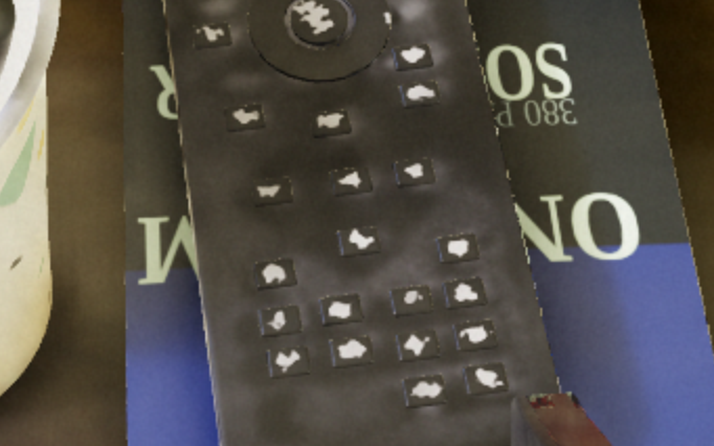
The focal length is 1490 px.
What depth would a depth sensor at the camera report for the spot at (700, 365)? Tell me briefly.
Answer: Close to 279 mm.
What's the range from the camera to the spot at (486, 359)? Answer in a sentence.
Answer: It's 252 mm away.
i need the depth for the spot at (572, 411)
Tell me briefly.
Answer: Around 174 mm.
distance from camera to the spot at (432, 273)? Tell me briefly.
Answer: 258 mm from the camera.
